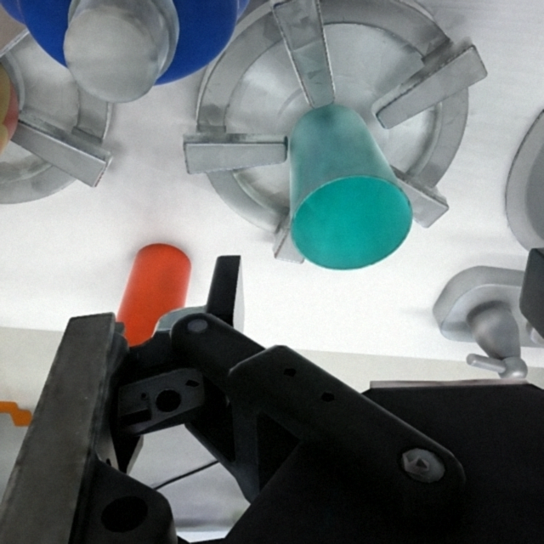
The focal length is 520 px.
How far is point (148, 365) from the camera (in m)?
0.109
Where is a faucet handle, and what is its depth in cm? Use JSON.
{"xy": [505, 350], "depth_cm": 31.5}
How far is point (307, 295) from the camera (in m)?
0.344
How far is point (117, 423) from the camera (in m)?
0.109
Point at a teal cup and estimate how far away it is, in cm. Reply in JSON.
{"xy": [328, 201], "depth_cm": 24.8}
